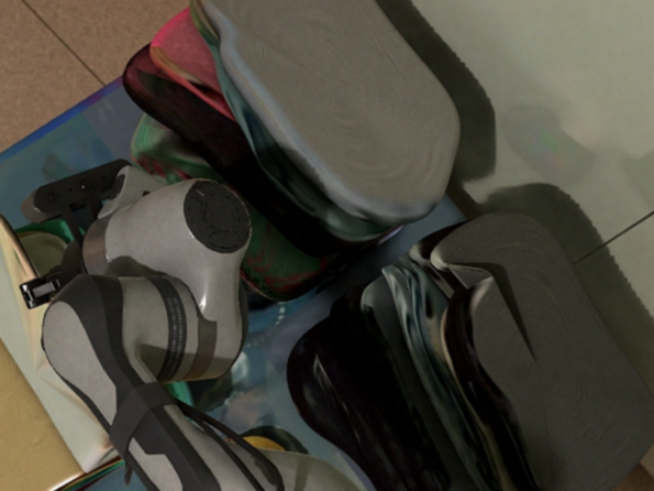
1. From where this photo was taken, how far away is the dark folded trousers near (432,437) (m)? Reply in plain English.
That's 1.21 m.
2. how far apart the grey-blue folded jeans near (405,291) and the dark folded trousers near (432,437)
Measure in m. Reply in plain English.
I'd say 0.17 m.
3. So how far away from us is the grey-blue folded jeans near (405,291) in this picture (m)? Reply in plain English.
Depth: 1.19 m.
